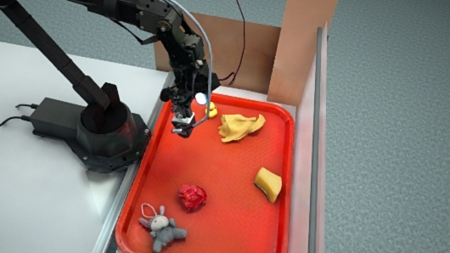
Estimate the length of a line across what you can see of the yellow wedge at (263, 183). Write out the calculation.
True span ≈ 5.9 cm
Opposite edges: (254, 178), (279, 192)
Span in the image = √((279 − 254)² + (192 − 178)²) = 29 px
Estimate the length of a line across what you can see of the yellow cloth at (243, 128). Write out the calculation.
True span ≈ 9.0 cm
Opposite edges: (218, 128), (258, 128)
Span in the image = 258 − 218 = 40 px
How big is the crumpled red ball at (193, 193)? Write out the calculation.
True span ≈ 5.0 cm
Opposite edges: (180, 200), (204, 188)
Span in the image = √((204 − 180)² + (200 − 188)²) = 27 px
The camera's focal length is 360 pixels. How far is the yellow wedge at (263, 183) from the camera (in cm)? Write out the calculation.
Distance from the camera = focal length × true span / span in the image = 360 × 5.9 / 29 = 73.2 cm
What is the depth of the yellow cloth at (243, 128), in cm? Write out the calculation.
Distance from the camera = focal length × true span / span in the image = 360 × 9.0 / 40 = 81.0 cm
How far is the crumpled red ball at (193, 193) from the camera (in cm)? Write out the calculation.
Distance from the camera = focal length × true span / span in the image = 360 × 5.0 / 27 = 66.7 cm
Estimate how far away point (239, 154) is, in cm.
77.7
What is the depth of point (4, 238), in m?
0.623
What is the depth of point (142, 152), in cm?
73.4
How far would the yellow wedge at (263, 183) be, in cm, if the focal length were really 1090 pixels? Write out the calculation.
Distance from the camera = focal length × true span / span in the image = 1090 × 5.9 / 29 = 221.8 cm
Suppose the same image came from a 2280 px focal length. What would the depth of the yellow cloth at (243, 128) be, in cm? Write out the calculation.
Distance from the camera = focal length × true span / span in the image = 2280 × 9.0 / 40 = 513.0 cm
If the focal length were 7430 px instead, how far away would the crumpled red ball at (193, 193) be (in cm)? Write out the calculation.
Distance from the camera = focal length × true span / span in the image = 7430 × 5.0 / 27 = 1375.9 cm
